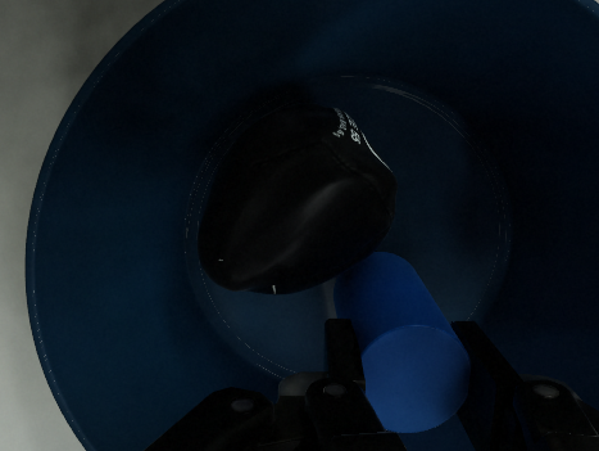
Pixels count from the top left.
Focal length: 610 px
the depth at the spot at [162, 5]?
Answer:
14 cm
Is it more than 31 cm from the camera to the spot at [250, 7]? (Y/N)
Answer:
N
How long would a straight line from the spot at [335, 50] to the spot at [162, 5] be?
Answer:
6 cm
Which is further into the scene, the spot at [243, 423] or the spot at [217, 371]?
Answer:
the spot at [217, 371]
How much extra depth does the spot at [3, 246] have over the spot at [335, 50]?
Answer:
3 cm
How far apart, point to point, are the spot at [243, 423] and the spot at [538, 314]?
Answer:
13 cm
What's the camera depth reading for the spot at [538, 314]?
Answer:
20 cm
